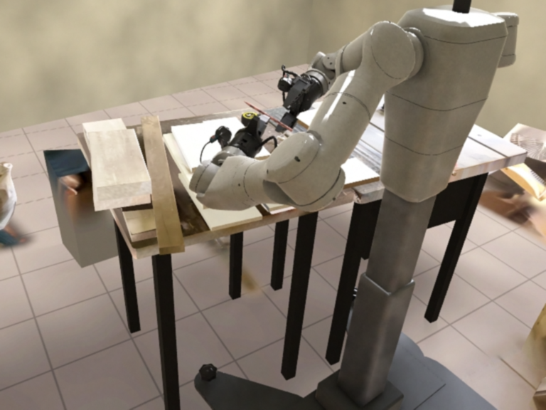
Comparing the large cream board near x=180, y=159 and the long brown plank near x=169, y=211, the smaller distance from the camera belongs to the long brown plank.
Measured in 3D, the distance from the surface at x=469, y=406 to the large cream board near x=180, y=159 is 1.314m.
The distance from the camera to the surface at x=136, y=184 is 1.131m.
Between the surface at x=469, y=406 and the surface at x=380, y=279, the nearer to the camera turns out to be the surface at x=380, y=279.
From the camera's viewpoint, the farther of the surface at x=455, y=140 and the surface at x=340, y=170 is the surface at x=455, y=140.
